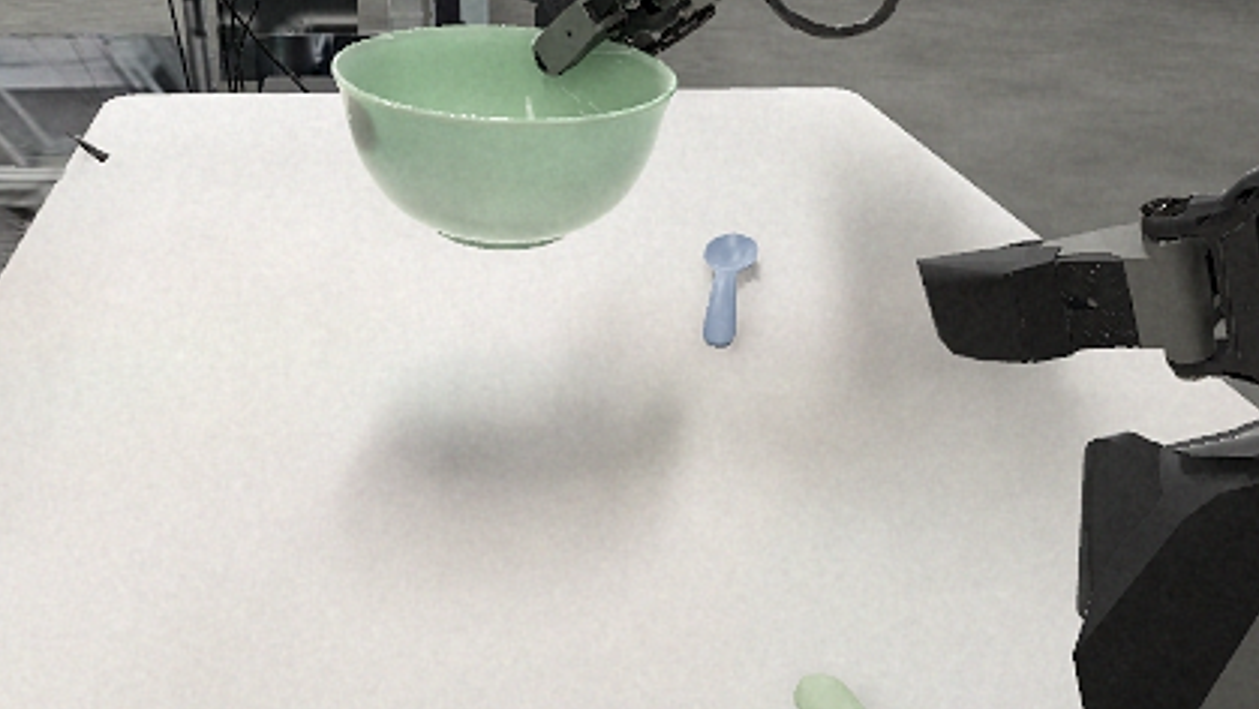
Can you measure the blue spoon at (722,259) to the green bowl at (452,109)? 31.0 cm.
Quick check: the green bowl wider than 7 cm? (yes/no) Yes.
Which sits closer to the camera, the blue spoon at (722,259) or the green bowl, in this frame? The green bowl.
